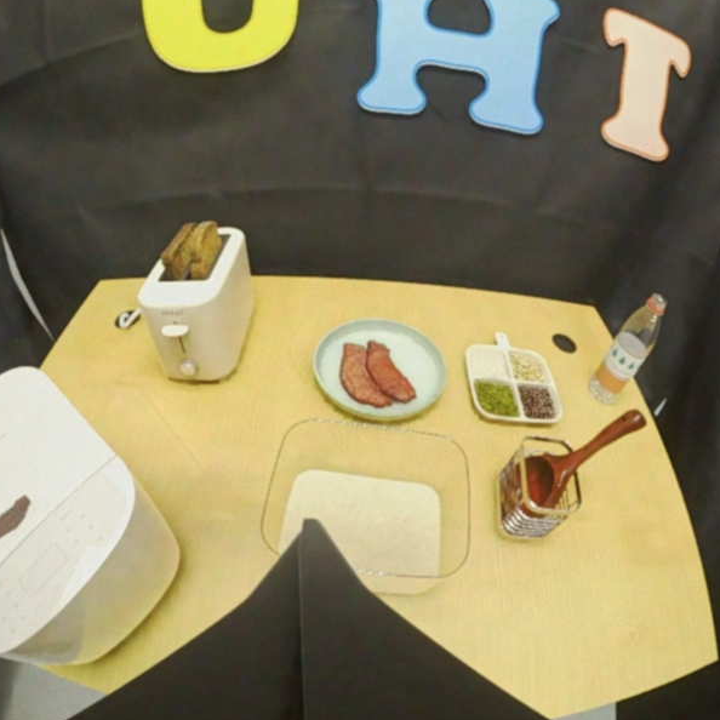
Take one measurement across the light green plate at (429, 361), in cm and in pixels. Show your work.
Physical span ≈ 21.0 cm
Edge pixels: (313, 369), (446, 369)
Span in the image = 446 − 313 = 133 px
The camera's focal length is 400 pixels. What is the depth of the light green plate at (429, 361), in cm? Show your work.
Distance = focal length × physical span ÷ span in the image = 400 × 21.0 ÷ 133 = 63.2 cm
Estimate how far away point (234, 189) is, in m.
0.757
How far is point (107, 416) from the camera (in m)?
0.586
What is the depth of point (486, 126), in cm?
60.5
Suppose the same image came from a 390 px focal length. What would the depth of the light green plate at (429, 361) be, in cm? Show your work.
Distance = focal length × physical span ÷ span in the image = 390 × 21.0 ÷ 133 = 61.6 cm
